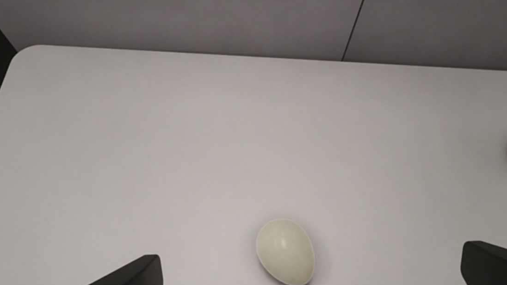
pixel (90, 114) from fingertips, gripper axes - 203 mm to the left, 2 mm up and 319 mm forward
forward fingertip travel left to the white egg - 184 mm
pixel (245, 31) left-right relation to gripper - left
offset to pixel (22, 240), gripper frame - 240 mm to the left, 103 mm down and 225 mm forward
